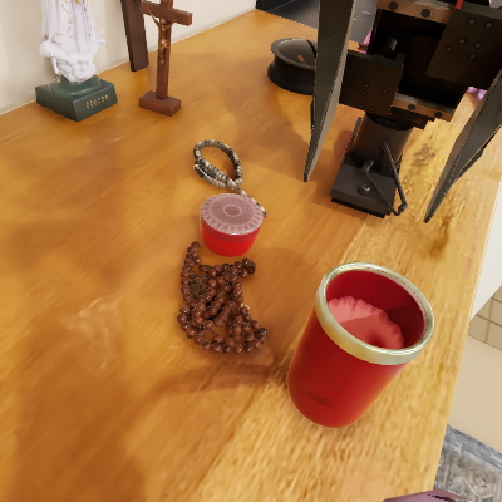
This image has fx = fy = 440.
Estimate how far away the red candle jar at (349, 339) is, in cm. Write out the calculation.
Actual size ≈ 12.6 cm
Edges: (292, 402), (406, 277)
Size in the image = √((406 − 292)² + (402 − 277)²) = 169 px
Depth = focal length × actual size / size in the image = 440 × 12.6 / 169 = 32.8 cm
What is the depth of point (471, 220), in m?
0.55
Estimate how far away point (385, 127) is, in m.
0.52
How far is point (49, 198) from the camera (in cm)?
47.5
